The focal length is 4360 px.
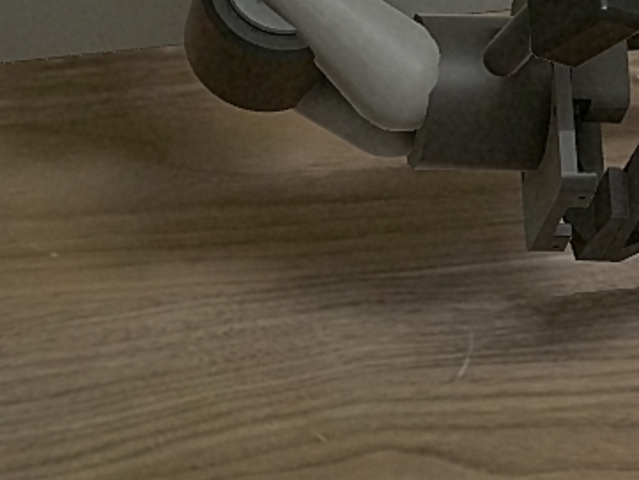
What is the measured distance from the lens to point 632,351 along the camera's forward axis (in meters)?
1.661

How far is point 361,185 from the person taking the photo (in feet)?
5.581

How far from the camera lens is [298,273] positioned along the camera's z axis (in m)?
1.689

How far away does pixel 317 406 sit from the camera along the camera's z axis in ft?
5.467

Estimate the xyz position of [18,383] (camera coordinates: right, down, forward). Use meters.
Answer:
(-0.115, 0.055, 1.684)

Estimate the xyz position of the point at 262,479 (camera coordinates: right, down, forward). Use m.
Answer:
(-0.021, 0.091, 1.657)

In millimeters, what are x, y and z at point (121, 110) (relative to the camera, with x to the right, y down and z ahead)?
(-78, -51, 1725)

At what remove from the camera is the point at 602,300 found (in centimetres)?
167.1

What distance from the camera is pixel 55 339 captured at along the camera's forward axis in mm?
1690

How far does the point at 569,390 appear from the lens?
1657mm

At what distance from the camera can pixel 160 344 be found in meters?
1.684

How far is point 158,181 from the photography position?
1711 millimetres
